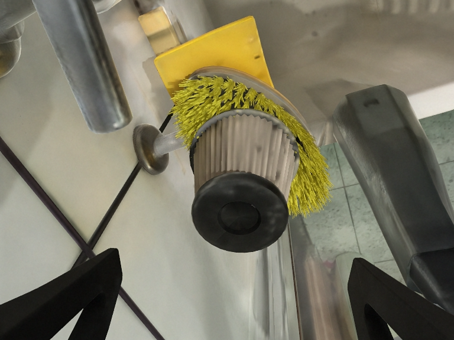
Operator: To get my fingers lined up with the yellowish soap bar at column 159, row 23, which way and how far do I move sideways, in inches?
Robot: Left: 3.2 in
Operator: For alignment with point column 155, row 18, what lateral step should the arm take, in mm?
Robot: Left: 85 mm
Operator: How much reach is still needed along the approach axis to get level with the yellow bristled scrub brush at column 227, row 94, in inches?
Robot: 4.3 in
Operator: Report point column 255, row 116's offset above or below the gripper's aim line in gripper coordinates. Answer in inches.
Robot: Up: 1.0 in
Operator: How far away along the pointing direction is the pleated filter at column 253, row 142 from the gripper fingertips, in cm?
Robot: 7.5 cm
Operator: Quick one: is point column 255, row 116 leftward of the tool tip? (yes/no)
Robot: No
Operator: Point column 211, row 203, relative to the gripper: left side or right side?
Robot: Left
